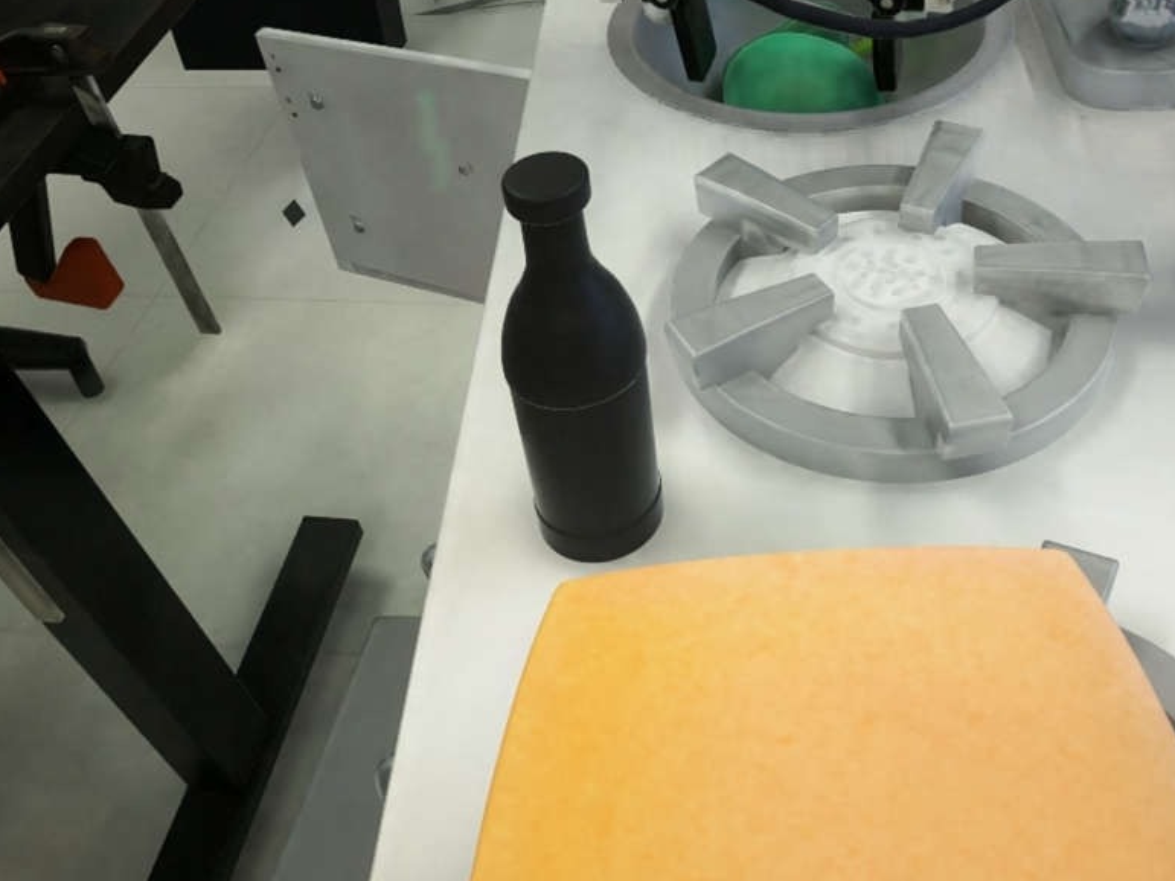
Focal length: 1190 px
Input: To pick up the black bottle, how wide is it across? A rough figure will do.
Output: I'd say 3 centimetres.
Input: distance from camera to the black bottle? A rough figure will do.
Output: 26 centimetres or so.
